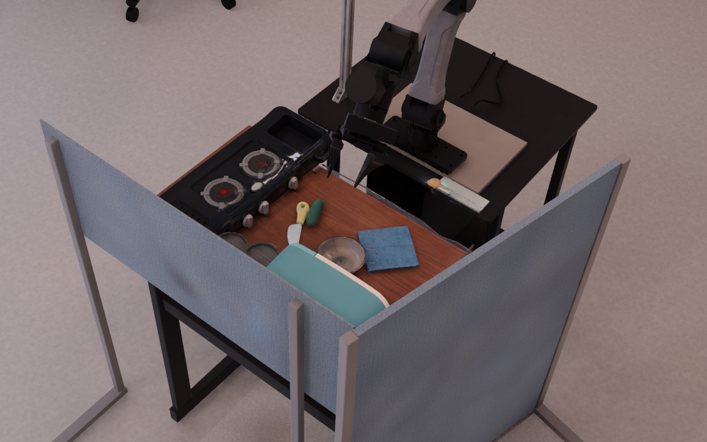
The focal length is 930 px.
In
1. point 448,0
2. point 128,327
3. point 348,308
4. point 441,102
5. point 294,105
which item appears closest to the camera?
point 348,308

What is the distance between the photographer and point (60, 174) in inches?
71.96

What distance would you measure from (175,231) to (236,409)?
86.8 centimetres

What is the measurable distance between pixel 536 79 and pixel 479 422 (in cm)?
83.0

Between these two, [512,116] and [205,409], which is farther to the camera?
[205,409]

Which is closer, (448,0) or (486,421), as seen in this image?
(448,0)

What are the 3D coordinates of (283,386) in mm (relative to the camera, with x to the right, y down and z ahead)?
(-143, 336, 1896)

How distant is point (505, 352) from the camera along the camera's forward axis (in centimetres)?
200.0

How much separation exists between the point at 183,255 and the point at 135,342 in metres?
0.91

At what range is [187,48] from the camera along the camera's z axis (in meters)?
3.42

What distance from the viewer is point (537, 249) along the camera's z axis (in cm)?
175.8

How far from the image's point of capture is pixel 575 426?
242.3 centimetres

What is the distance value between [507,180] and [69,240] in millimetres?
1416

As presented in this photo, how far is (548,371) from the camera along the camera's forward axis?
2.31m

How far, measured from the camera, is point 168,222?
5.537 feet

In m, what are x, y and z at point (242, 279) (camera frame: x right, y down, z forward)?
(-0.195, 0.103, 1.633)

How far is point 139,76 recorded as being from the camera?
3.30 metres

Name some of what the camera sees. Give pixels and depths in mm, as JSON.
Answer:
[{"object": "toy knife", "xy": [300, 209], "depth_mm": 1906}]
